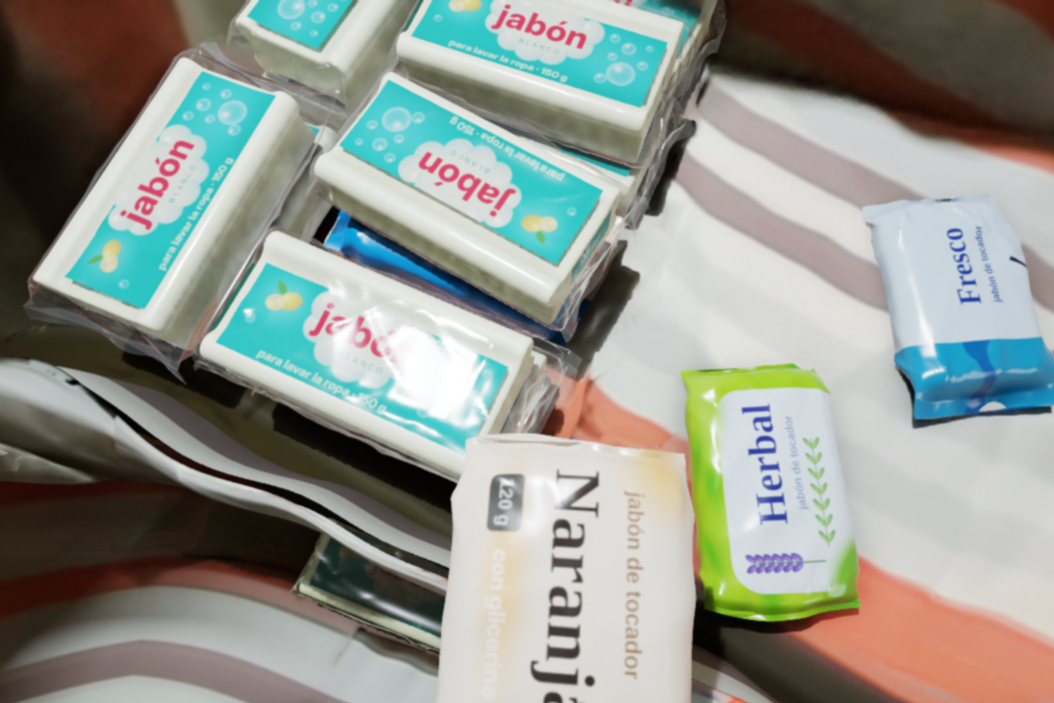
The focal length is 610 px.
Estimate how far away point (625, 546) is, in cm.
13.2
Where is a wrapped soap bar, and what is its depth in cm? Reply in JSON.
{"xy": [964, 276], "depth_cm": 25.6}
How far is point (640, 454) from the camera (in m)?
0.147
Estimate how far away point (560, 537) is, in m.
0.132
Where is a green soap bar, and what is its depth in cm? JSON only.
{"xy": [764, 554], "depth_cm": 22.9}
